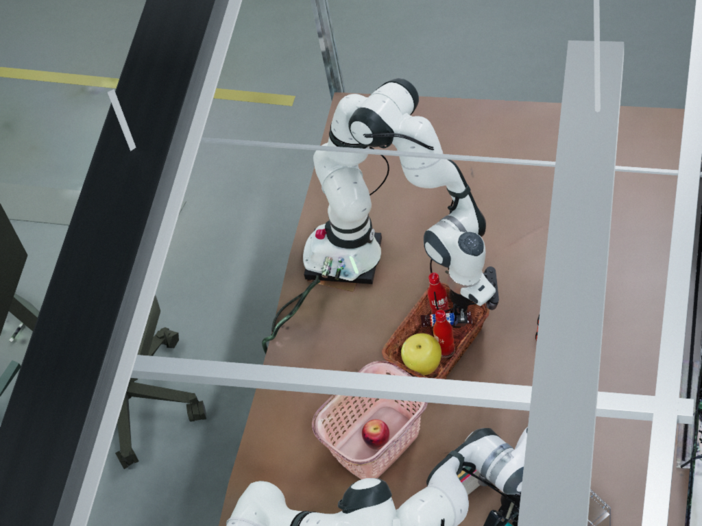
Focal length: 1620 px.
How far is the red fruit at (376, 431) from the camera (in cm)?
433.9
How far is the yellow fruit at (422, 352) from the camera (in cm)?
441.4
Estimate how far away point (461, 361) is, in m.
4.451
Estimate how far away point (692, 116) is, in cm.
329.3
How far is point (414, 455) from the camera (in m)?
4.298
